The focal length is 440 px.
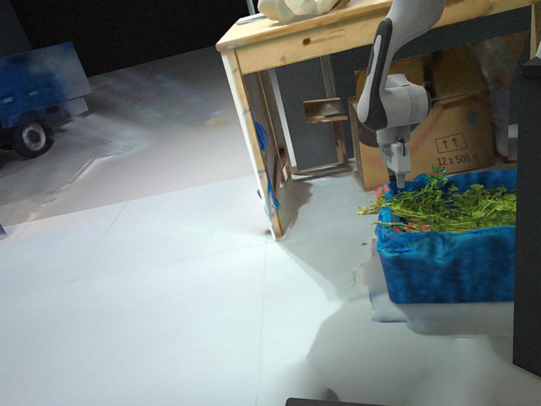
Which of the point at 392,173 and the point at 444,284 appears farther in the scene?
the point at 392,173

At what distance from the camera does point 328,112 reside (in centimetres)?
179.4

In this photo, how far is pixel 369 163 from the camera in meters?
1.78

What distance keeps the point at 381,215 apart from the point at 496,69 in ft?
2.46

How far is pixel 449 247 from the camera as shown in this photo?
3.571 ft

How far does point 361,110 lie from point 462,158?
0.88 meters

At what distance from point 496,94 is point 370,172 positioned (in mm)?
535

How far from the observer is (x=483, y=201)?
4.110 feet

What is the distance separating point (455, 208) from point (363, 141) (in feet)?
1.66

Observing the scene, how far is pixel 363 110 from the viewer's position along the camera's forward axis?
3.492 ft

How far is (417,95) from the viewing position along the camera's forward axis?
1.06 m

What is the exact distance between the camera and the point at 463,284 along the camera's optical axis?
1142 mm

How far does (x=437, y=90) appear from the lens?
5.203 ft

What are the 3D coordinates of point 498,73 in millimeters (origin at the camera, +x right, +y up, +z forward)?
(800, 455, 1537)

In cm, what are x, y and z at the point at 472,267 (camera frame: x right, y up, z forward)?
(51.1, -16.4, 110.8)

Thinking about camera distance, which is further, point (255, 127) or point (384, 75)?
point (255, 127)

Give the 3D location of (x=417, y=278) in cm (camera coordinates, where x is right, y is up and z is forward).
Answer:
(39.1, -20.1, 116.7)

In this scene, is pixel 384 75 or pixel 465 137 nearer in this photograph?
pixel 384 75

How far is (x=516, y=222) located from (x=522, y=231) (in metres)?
0.02

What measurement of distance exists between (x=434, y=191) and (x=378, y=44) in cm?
52.3

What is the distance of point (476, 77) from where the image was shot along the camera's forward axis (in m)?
1.55

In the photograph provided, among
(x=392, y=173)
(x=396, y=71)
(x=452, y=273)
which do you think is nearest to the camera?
(x=452, y=273)

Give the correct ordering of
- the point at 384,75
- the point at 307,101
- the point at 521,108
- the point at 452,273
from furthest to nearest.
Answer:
the point at 307,101, the point at 452,273, the point at 384,75, the point at 521,108
